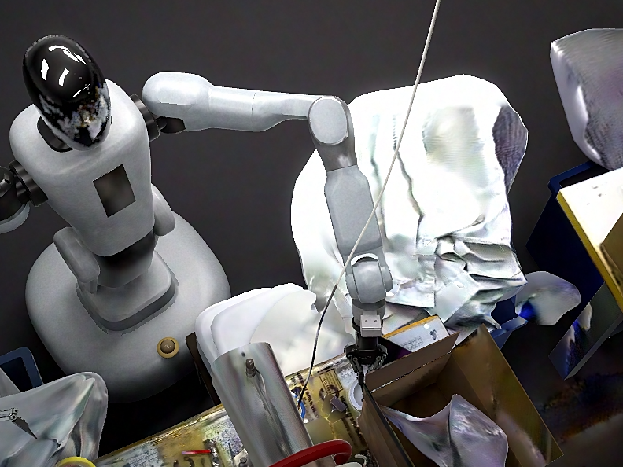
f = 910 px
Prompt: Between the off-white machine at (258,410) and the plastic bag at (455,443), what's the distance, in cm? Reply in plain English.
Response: The real-world distance between the off-white machine at (258,410) and the plastic bag at (455,443) is approximately 41 cm.

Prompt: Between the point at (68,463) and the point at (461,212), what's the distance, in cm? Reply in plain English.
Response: The real-world distance between the point at (68,463) and the point at (461,212) is approximately 114 cm.

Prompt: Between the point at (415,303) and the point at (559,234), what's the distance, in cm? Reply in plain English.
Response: The real-world distance between the point at (415,303) and the point at (559,234) is approximately 73 cm.

